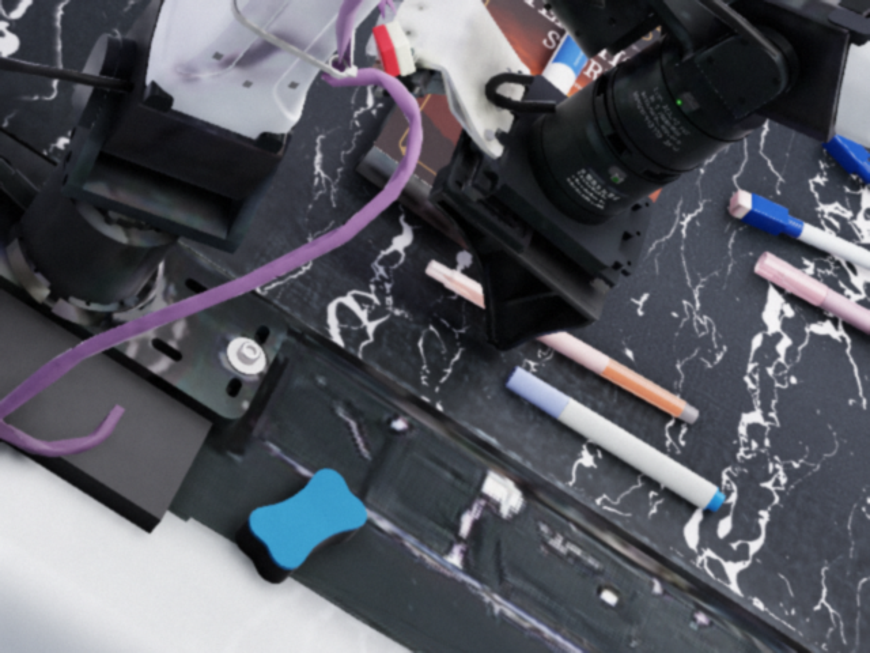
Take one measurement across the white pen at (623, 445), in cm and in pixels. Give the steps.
Physical size ≈ 9.1 cm
Endpoints: (564, 409), (720, 504)
Size in pixels = √((720 − 564)² + (504 − 409)²) = 183 px
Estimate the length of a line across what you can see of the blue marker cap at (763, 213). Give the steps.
Physical size ≈ 4.2 cm
Endpoints: (730, 199), (801, 230)
Size in pixels = √((801 − 730)² + (230 − 199)²) = 77 px
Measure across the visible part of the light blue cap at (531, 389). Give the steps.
Physical size ≈ 3.1 cm
Endpoints: (508, 375), (563, 408)
Size in pixels = √((563 − 508)² + (408 − 375)²) = 64 px
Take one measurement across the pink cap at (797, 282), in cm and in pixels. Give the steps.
Physical size ≈ 4.0 cm
Endpoints: (758, 260), (824, 297)
Size in pixels = √((824 − 758)² + (297 − 260)²) = 76 px
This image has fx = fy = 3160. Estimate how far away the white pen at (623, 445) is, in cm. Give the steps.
Depth = focal length × physical size / size in pixels = 3160 × 9.1 / 183 = 157.1 cm
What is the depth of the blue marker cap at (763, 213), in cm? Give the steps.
Depth = focal length × physical size / size in pixels = 3160 × 4.2 / 77 = 172.4 cm
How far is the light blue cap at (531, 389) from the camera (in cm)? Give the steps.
Depth = focal length × physical size / size in pixels = 3160 × 3.1 / 64 = 153.1 cm
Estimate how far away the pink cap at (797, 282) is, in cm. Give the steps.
Depth = focal length × physical size / size in pixels = 3160 × 4.0 / 76 = 166.3 cm
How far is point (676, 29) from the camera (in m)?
1.363
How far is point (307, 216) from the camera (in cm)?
153.3
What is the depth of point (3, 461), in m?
1.378
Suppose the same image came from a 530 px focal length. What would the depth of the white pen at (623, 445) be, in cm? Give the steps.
Depth = focal length × physical size / size in pixels = 530 × 9.1 / 183 = 26.4 cm
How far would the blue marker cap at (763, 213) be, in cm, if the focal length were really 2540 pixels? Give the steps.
Depth = focal length × physical size / size in pixels = 2540 × 4.2 / 77 = 138.5 cm
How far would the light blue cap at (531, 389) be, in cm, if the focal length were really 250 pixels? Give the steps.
Depth = focal length × physical size / size in pixels = 250 × 3.1 / 64 = 12.1 cm
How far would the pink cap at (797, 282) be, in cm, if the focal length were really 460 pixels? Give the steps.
Depth = focal length × physical size / size in pixels = 460 × 4.0 / 76 = 24.2 cm
